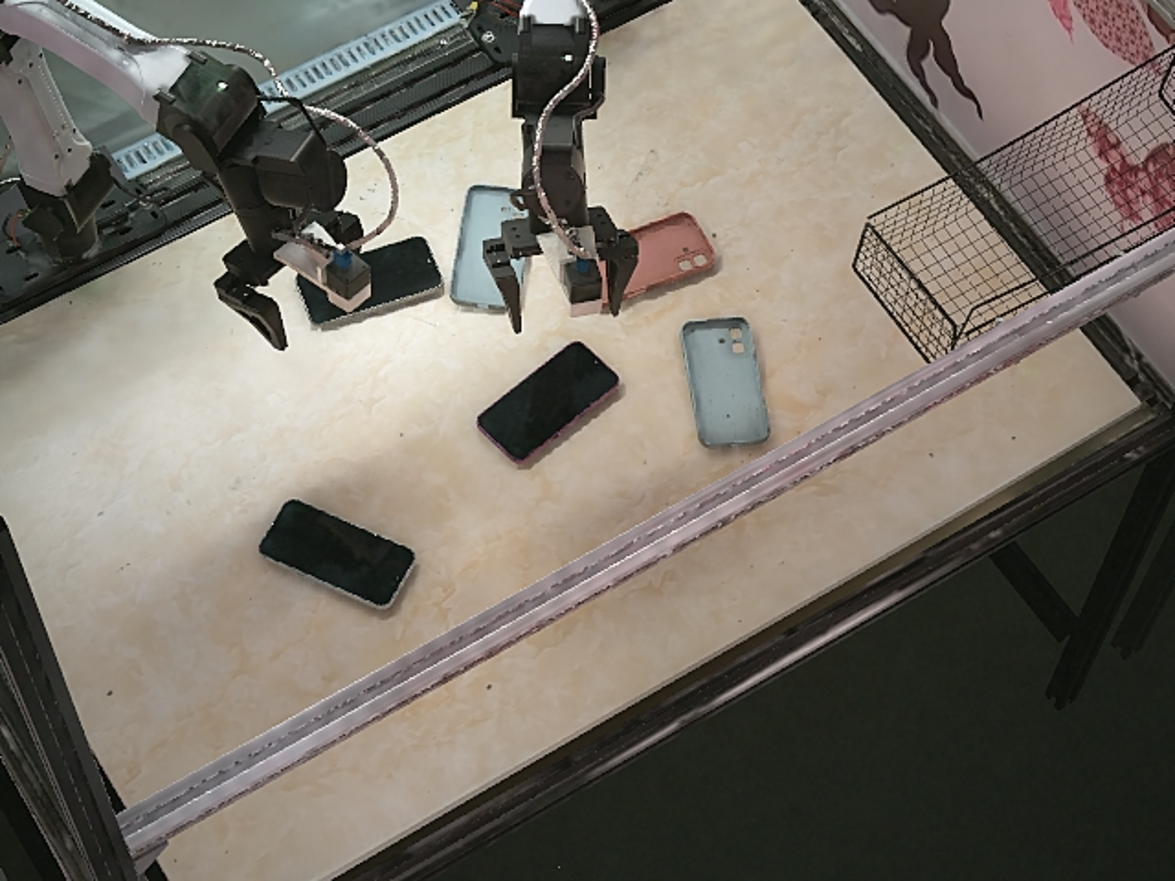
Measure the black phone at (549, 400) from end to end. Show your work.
Real span: about 14.8 cm
Edge pixels: (494, 445), (600, 359)
Span in the image = sqrt((600 - 494)^2 + (445 - 359)^2) = 136 px
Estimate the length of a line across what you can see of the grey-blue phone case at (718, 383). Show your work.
Real span: about 7.5 cm
Edge pixels: (689, 389), (759, 376)
Span in the image = sqrt((759 - 689)^2 + (389 - 376)^2) = 71 px
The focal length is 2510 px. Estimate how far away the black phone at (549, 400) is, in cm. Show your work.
Depth = focal length * real span / span in the image = 2510 * 14.8 / 136 = 273.1 cm
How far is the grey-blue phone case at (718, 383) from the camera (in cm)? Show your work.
Depth = focal length * real span / span in the image = 2510 * 7.5 / 71 = 265.1 cm
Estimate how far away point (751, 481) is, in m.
2.071
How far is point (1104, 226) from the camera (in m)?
2.654
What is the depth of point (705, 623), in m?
2.469
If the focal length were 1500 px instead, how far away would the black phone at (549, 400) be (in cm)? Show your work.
Depth = focal length * real span / span in the image = 1500 * 14.8 / 136 = 163.2 cm
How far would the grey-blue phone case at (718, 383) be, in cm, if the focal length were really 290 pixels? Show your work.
Depth = focal length * real span / span in the image = 290 * 7.5 / 71 = 30.6 cm
